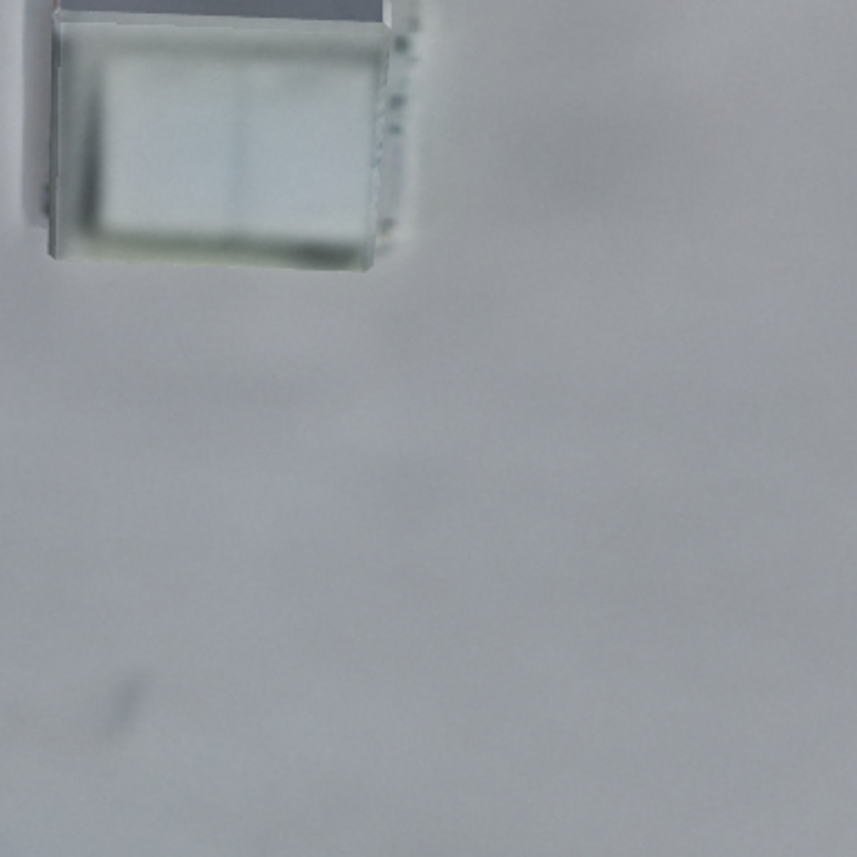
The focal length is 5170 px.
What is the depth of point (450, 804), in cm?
147.8
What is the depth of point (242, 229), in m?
1.321
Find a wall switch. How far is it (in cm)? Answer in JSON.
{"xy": [162, 121], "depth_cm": 129.8}
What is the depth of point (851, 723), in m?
1.446
